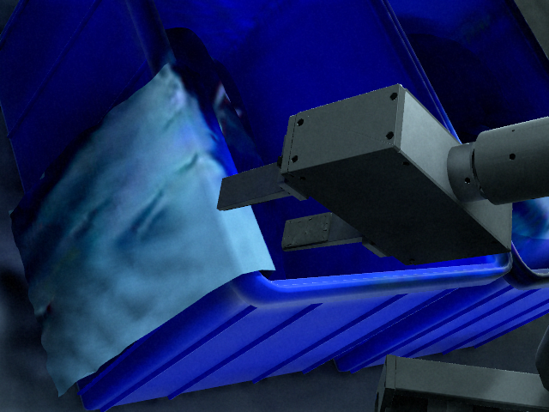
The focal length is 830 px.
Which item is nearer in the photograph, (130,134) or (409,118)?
(409,118)

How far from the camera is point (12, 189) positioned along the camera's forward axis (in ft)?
3.972

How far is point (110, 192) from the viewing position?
92.1 cm

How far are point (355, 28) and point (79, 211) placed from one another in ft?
1.927

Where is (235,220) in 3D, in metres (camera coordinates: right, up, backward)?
(-0.039, -0.014, -0.827)

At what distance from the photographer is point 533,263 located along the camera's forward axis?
1.343 metres

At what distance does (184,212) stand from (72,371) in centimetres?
24.2

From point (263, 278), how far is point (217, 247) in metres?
0.055

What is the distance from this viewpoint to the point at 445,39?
1572 millimetres

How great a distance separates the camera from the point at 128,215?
89.6cm

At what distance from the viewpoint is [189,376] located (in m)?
1.102

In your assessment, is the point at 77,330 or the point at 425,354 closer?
the point at 77,330

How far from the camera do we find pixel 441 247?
1.905 ft

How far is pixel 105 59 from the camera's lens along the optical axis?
103.7 centimetres

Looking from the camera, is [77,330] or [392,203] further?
[77,330]

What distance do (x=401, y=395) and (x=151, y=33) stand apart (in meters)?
0.531

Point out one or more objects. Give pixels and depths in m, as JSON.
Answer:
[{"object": "light denim garment", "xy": [123, 202], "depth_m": 0.902}]

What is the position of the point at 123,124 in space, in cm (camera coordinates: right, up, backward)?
(-16.6, 9.0, -91.7)
